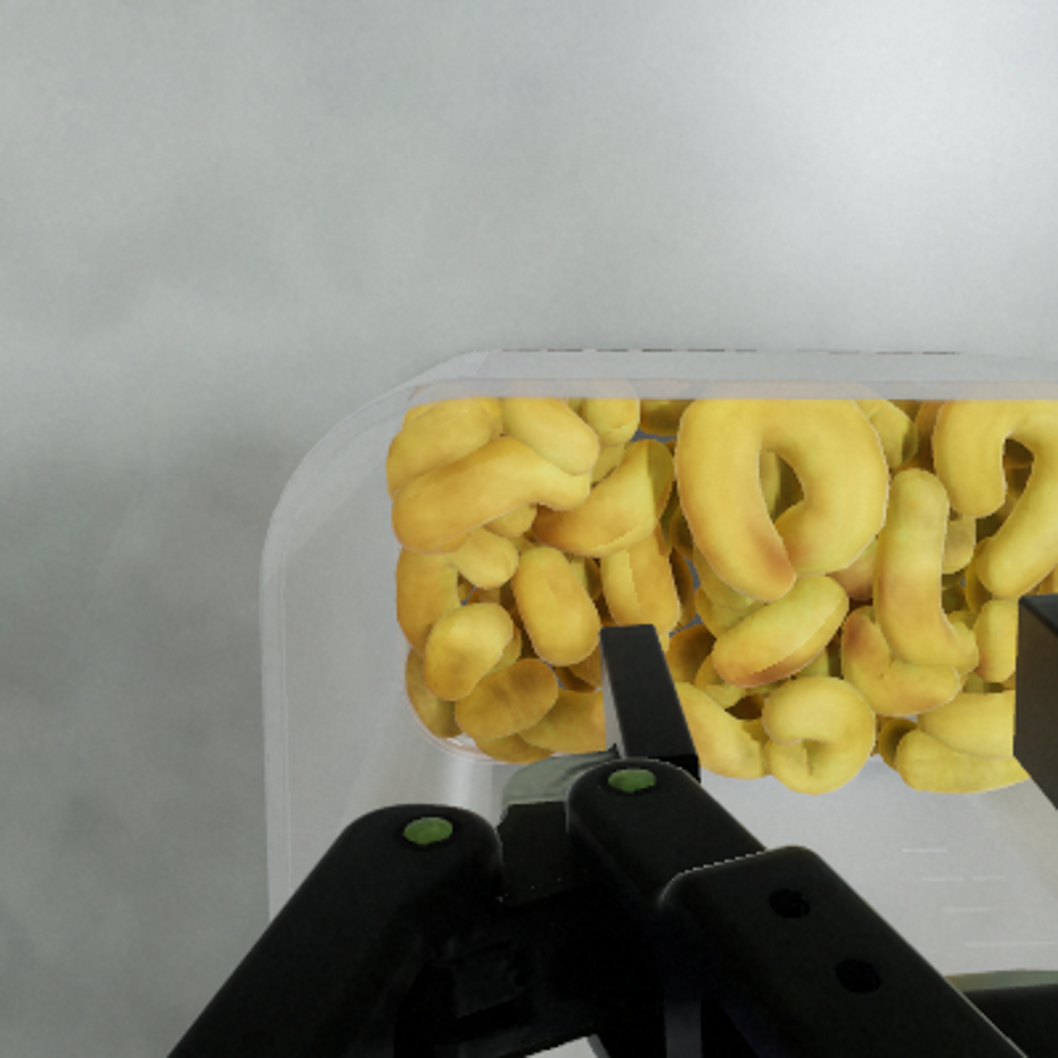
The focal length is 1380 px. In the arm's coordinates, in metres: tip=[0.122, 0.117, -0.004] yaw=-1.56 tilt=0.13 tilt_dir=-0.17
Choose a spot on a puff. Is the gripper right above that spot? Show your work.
Puff: pixel (815, 453)
Spot straight below the gripper: (724, 546)
Offset right in the picture ≈ 0.017 m
Offset up in the picture ≈ 0.016 m
Picture right, in the arm's axes = (cos(yaw), sin(yaw)) = (cos(-1.56), sin(-1.56)) = (0.011, -1.000)
Picture up, in the arm's axes = (-sin(yaw), cos(yaw)) = (1.000, 0.011)
Move = offset right * picture right + offset up * picture up = 0.017 * (0.011, -1.000) + 0.016 * (1.000, 0.011) = (0.016, -0.017) m
Target = tip + move = (0.122, 0.117) + (0.016, -0.017) = (0.138, 0.100) m
Distance to move = sqrt(0.016^2 + (-0.017)^2) = 0.023 m
Lined up (within 0.02 m)? 0.023 >= 0.02, so no
